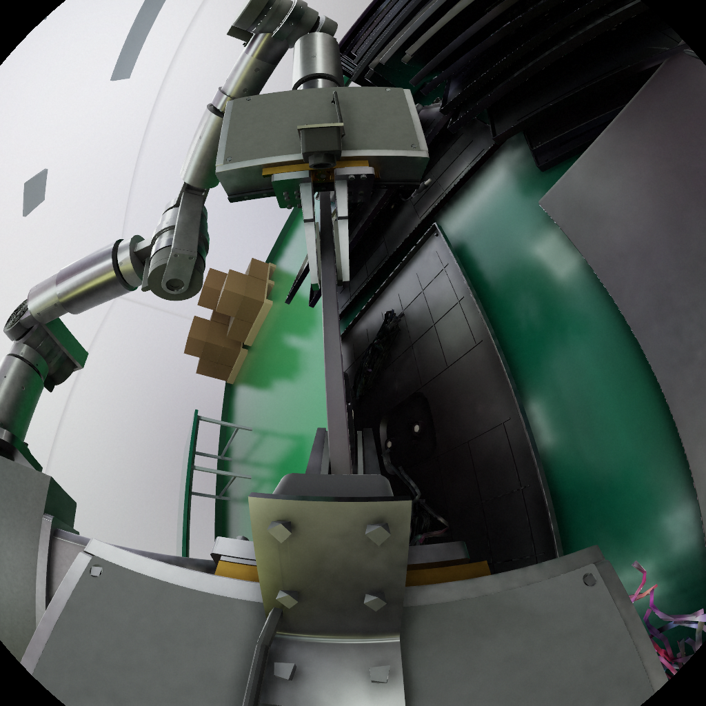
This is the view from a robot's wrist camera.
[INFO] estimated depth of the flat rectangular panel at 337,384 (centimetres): 14.4
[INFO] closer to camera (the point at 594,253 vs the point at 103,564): point at 103,564
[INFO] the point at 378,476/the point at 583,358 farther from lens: point at 583,358
